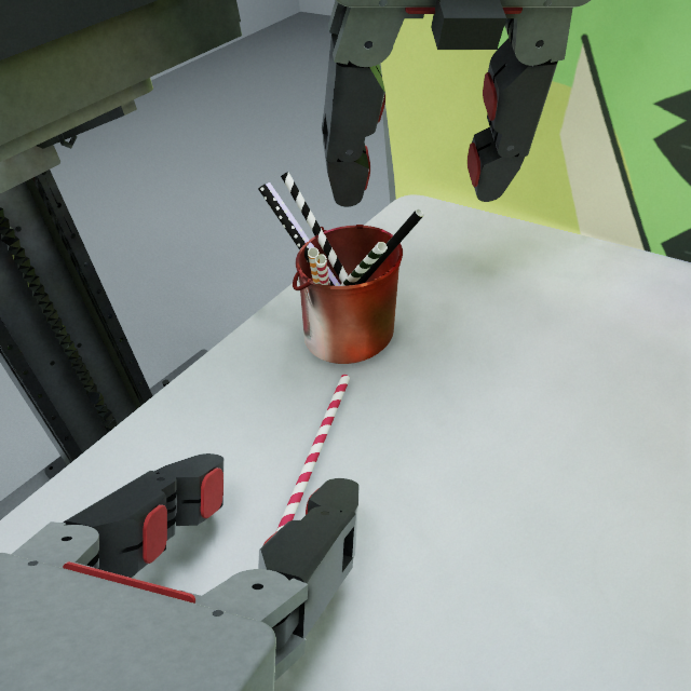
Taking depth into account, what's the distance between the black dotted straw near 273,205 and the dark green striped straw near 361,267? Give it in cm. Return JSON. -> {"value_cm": 12.9}
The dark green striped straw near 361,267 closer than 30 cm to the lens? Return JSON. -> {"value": false}
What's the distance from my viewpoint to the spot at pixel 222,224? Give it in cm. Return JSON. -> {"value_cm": 234.2}
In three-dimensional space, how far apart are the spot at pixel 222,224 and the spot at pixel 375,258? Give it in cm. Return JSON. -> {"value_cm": 188.1}
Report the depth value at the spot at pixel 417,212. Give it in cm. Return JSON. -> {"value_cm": 57.3}
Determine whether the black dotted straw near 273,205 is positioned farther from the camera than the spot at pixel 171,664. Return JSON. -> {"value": true}
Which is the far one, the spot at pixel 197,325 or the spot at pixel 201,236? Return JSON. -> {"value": "spot at pixel 201,236"}
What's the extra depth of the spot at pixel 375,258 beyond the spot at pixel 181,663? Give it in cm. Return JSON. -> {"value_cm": 27.4}
